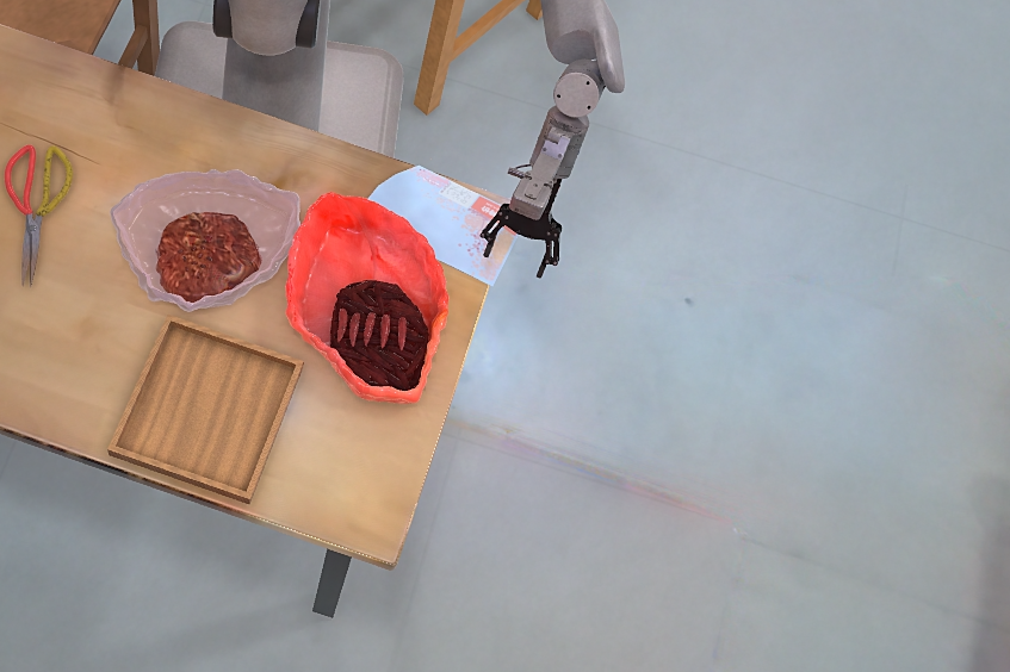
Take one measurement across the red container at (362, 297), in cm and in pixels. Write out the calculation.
Real size ≈ 22.9 cm
Endpoints: (288, 273), (444, 325)
Apparent size = sqrt((444 - 288)^2 + (325 - 273)^2) = 164 px
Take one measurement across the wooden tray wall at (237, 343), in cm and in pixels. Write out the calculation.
Real size ≈ 20.1 cm
Endpoints: (165, 318), (302, 366)
Apparent size = sqrt((302 - 165)^2 + (366 - 318)^2) = 145 px
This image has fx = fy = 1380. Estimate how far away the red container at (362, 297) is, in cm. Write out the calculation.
Depth = focal length * real size / apparent size = 1380 * 22.9 / 164 = 192.7 cm
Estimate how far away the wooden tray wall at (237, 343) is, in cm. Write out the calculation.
Depth = focal length * real size / apparent size = 1380 * 20.1 / 145 = 191.3 cm
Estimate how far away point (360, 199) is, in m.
1.980
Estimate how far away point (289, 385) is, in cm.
189.0
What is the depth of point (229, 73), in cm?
237.6
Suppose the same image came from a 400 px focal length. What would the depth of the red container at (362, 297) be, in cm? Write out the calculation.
Depth = focal length * real size / apparent size = 400 * 22.9 / 164 = 55.9 cm
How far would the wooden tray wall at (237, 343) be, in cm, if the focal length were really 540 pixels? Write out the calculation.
Depth = focal length * real size / apparent size = 540 * 20.1 / 145 = 74.9 cm
